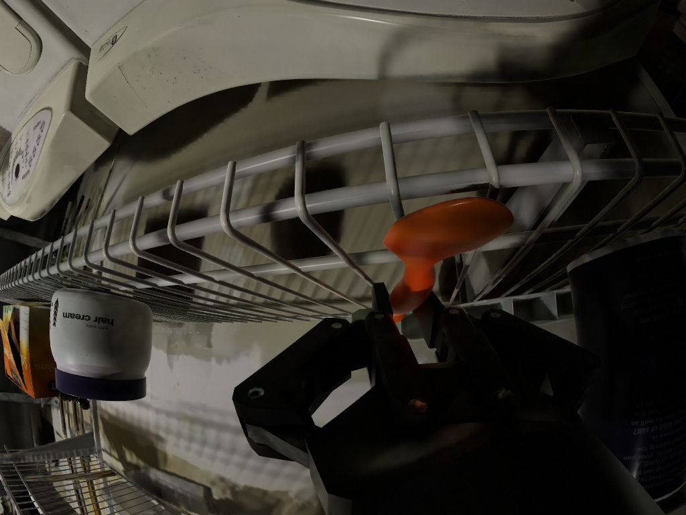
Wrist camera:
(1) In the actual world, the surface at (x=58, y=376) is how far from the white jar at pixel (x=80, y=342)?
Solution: 4.7 centimeters
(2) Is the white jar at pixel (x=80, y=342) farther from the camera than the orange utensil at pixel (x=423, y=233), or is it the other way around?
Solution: The white jar
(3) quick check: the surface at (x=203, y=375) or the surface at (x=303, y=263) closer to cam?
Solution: The surface at (x=303, y=263)
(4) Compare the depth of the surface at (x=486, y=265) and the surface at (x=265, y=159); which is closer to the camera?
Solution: The surface at (x=265, y=159)
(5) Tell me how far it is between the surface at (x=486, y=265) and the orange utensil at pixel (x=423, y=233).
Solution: 16.3 centimeters
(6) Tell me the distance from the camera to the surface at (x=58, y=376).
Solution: 14.3 centimeters
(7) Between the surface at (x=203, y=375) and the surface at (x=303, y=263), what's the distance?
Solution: 43.1 centimeters
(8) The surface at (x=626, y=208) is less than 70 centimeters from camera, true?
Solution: Yes
